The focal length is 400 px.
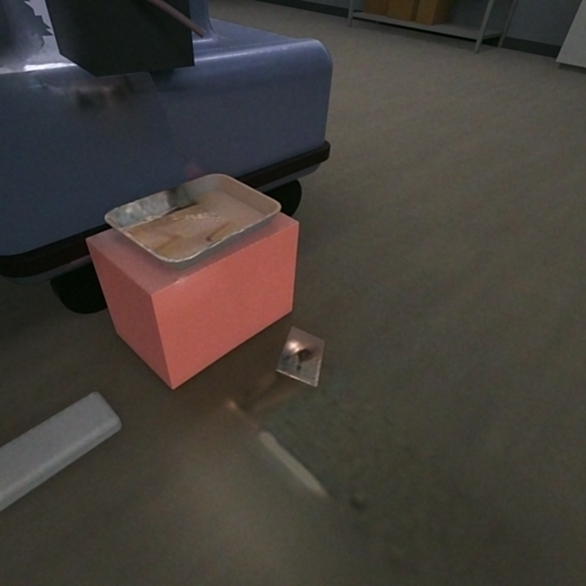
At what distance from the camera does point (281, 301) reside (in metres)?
0.727

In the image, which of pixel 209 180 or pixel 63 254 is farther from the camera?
pixel 209 180

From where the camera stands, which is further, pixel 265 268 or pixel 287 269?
pixel 287 269

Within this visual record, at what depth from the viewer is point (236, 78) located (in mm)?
676

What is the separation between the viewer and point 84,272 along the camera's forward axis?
676mm

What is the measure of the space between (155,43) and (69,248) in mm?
307

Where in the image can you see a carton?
(148, 295)

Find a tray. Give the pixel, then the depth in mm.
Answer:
(210,208), 651 mm

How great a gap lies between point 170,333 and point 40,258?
21.5cm

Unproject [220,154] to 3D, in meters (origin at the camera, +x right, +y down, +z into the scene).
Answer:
(-0.133, -0.253, 0.727)

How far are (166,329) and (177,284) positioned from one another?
0.071 metres

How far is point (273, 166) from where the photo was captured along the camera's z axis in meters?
0.833

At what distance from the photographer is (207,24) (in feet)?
2.430

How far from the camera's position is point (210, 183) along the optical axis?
69.2 centimetres

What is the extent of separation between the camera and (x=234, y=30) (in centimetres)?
87.6

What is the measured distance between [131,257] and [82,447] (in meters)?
0.260

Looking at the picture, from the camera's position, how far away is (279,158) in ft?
2.781

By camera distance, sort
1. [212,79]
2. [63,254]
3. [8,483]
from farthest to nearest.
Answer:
[212,79] → [63,254] → [8,483]

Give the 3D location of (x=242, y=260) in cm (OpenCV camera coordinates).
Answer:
(-7.4, -4.8, 59.1)
